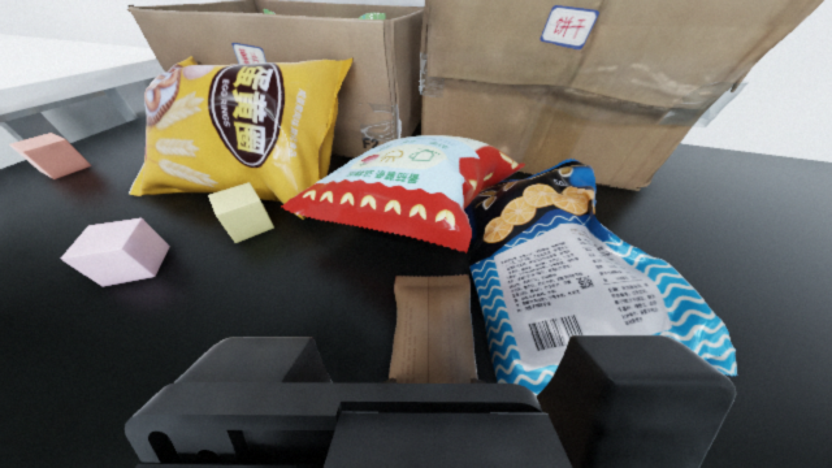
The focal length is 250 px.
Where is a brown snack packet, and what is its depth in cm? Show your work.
Location: (433, 319)
Opposite edges: (395, 328), (471, 328)
Apparent size = 471 - 395 = 76 px
Actual size ~ 5.0 cm
Distance = focal length * actual size / apparent size = 250 * 5.0 / 76 = 16.4 cm
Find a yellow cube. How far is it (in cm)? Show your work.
Location: (243, 209)
Opposite edges: (231, 187), (251, 236)
Apparent size = sqrt((251 - 231)**2 + (236 - 187)**2) = 53 px
Actual size ~ 4.7 cm
Distance = focal length * actual size / apparent size = 250 * 4.7 / 53 = 22.2 cm
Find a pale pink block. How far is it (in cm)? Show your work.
Location: (116, 259)
Opposite edges: (111, 222), (120, 283)
Apparent size = sqrt((120 - 111)**2 + (283 - 222)**2) = 62 px
Actual size ~ 4.7 cm
Distance = focal length * actual size / apparent size = 250 * 4.7 / 62 = 19.0 cm
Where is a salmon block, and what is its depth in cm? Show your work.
Location: (52, 150)
Opposite edges: (37, 169), (63, 139)
Apparent size = sqrt((63 - 37)**2 + (169 - 139)**2) = 40 px
Actual size ~ 4.6 cm
Distance = focal length * actual size / apparent size = 250 * 4.6 / 40 = 28.8 cm
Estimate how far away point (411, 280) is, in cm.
20.3
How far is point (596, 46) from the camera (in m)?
0.220
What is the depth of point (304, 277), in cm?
20.8
